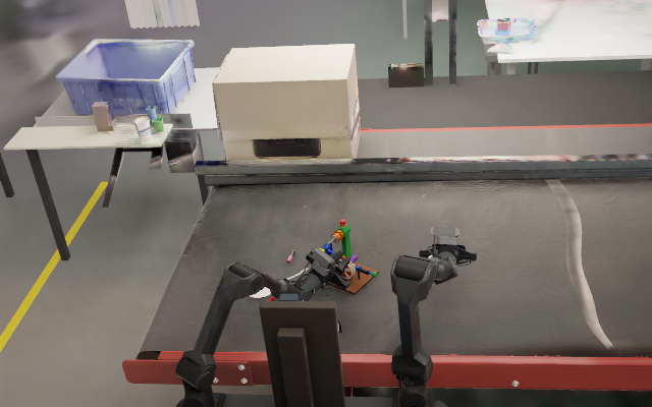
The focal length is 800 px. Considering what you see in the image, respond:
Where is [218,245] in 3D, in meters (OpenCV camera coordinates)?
(-0.377, 0.148, 2.810)

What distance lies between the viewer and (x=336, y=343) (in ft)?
6.11

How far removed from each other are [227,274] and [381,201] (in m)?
0.95

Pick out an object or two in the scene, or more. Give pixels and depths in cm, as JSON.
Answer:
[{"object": "long grey rail", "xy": [284, 169], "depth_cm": 308.3}, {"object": "paper cup", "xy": [142, 123], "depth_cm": 355.6}, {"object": "large carton", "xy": [248, 88], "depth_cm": 296.7}]

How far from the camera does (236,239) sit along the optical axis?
2832 millimetres

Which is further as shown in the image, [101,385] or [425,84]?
[425,84]

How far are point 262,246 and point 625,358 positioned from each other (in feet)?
4.03

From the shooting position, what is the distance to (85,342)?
3621 mm

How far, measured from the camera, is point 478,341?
2.30 meters

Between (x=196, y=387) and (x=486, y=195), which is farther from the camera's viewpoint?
(x=486, y=195)

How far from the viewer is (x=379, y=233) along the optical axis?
2.79 meters

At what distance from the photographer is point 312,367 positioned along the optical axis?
6.277 feet

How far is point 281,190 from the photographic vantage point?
3080 mm

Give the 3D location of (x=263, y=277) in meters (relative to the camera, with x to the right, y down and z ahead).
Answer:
(-0.169, 0.200, 2.166)

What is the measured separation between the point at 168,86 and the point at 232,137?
2.959 feet

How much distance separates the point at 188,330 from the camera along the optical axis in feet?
8.03

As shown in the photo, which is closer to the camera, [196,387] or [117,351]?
[196,387]

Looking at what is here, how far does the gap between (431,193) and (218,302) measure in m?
1.14
